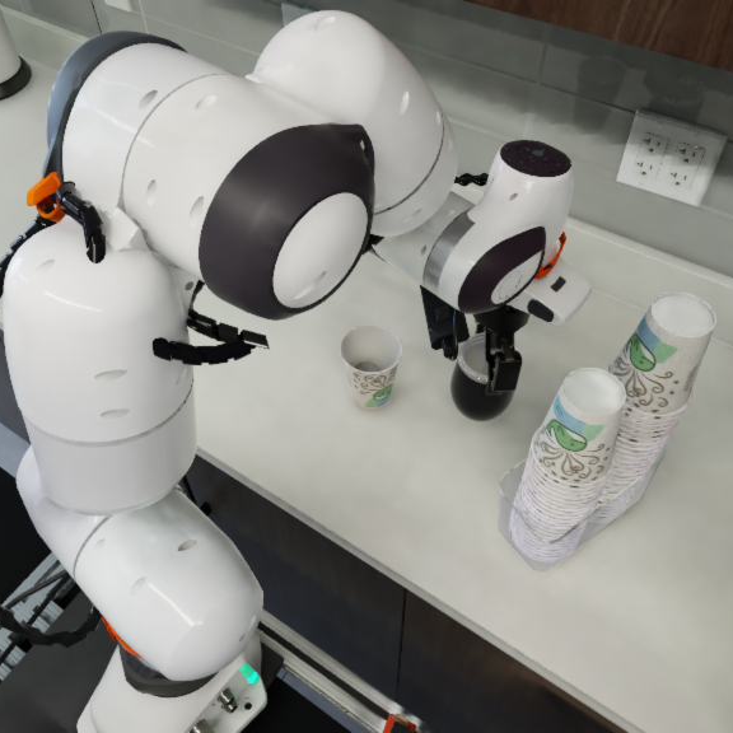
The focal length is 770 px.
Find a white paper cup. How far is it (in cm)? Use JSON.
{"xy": [354, 353], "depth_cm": 112.3}
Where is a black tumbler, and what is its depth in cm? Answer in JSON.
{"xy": [481, 411], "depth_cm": 102.9}
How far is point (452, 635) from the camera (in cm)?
108.4
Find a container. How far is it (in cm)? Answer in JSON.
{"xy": [546, 560], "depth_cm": 93.8}
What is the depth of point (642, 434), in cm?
84.8
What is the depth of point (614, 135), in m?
1.062
